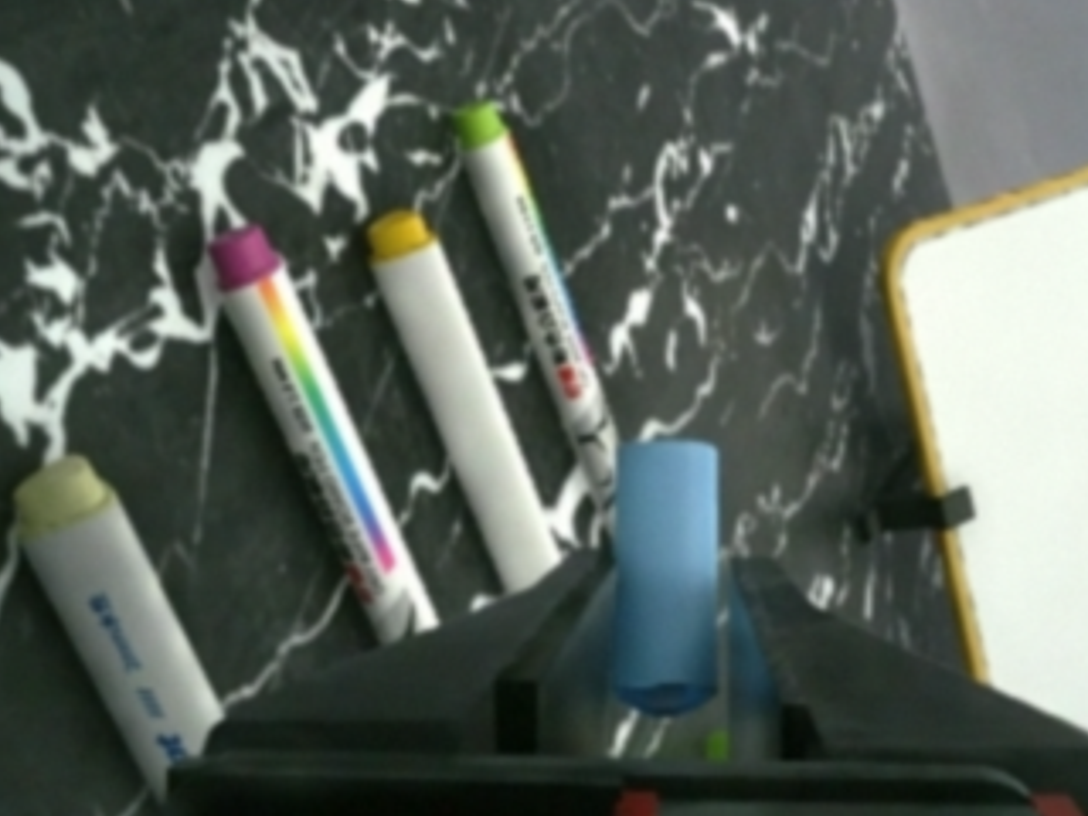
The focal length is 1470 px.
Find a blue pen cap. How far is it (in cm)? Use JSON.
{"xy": [657, 674], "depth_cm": 16.1}
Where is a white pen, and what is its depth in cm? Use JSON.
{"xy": [518, 549], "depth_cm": 29.0}
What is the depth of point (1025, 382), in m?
0.523
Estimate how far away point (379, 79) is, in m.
0.289
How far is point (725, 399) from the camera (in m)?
0.415
